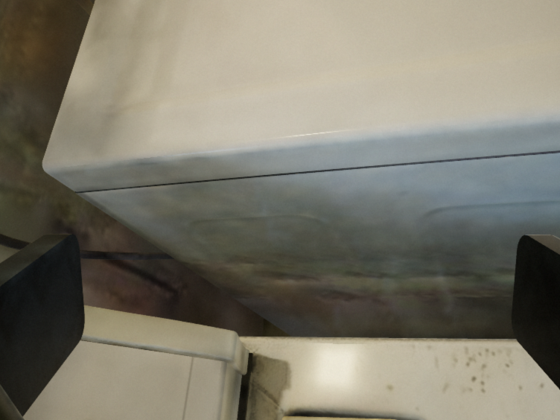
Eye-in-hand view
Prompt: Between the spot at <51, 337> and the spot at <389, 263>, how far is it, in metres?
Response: approx. 0.433 m

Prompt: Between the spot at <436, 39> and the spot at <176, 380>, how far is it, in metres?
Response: approx. 0.249 m

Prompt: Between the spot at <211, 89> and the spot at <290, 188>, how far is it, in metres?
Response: approx. 0.087 m

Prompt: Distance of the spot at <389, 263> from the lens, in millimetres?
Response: approx. 502 mm

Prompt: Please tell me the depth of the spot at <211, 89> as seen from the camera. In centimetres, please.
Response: approx. 37.4 cm

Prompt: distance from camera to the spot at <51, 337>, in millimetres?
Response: approx. 93 mm

